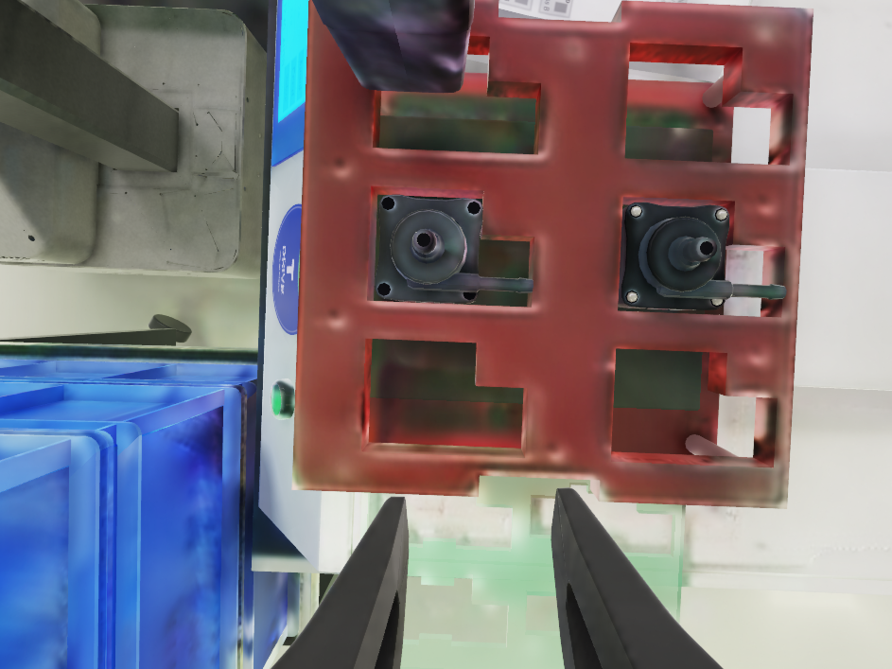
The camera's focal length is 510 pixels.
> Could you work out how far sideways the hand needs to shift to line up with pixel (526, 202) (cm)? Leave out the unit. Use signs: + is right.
2.1
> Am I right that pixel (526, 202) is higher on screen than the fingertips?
yes
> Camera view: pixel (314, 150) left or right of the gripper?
left
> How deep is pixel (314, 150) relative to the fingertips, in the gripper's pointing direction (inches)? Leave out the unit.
5.8
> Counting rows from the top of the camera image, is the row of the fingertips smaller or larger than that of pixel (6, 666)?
smaller
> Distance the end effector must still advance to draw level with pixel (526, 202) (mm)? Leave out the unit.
137
